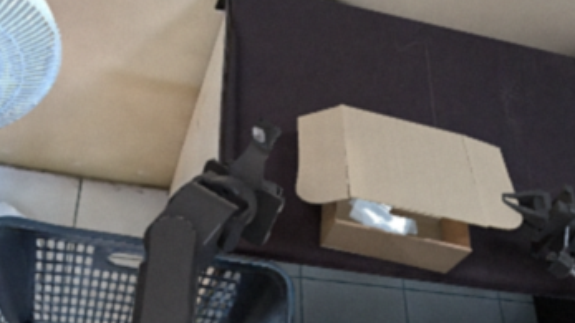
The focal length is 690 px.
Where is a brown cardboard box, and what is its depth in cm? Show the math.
Location: (370, 148)
Edges: (298, 168), (521, 216)
Size in pixels = sqrt((521 - 298)^2 + (216 - 168)^2) = 228 px
True size ≈ 32.9 cm
Distance from the camera = focal length * true size / size in pixels = 690 * 32.9 / 228 = 99.6 cm
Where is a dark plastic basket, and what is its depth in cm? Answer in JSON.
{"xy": [10, 267], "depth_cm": 96.5}
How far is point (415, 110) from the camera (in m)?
1.210
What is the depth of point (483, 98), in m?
1.276
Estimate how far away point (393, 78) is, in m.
1.234
